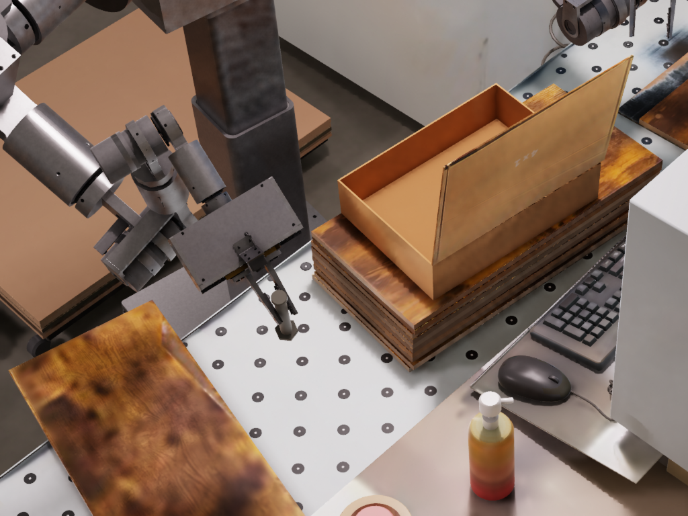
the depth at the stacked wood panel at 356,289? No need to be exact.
2.4 m from the camera.
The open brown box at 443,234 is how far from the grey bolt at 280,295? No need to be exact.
My estimate is 0.3 m.
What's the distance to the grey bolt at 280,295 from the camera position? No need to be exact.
Approximately 1.9 m.
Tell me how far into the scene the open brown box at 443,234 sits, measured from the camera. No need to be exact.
It's about 2.2 m away.
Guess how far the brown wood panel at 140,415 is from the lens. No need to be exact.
Close to 2.3 m.
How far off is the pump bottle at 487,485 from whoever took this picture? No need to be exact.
That's 2.0 m.
